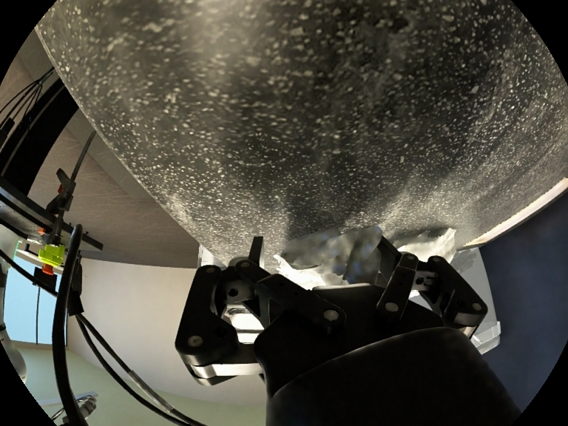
how far is it the flat strip at pixel 521,216 to the point at 206,125
1. 103.4 cm
2. 70.5 cm
3. 48.1 cm
4. 32.8 cm

3.

Find the distance between the point at 312,210 and the point at 434,277.
1. 19.1 cm
2. 60.0 cm
3. 10.8 cm
4. 33.8 cm

3.

How far does the point at 160,136 sit from the point at 428,134?
1. 30.4 cm
2. 14.4 cm

2.

Looking at this photo, what's the depth of the flat strip at pixel 521,216?
1. 13.5 cm
2. 33.4 cm
3. 21.2 cm

3.

Quick one: the point at 312,210 or the point at 245,111, which is farther out from the camera?
1. the point at 312,210
2. the point at 245,111

1.

Between the point at 245,111 and the point at 263,356, how far is it?
1. 19.0 cm
2. 9.7 cm
3. 37.1 cm
4. 4.9 cm

2.

